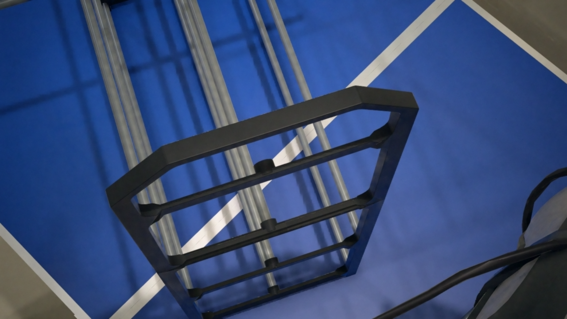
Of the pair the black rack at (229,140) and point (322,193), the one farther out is point (322,193).
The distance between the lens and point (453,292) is 35.5 inches.
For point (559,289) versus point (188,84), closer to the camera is point (559,289).
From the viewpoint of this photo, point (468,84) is 38.8 inches away.
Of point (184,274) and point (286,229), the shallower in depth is point (286,229).
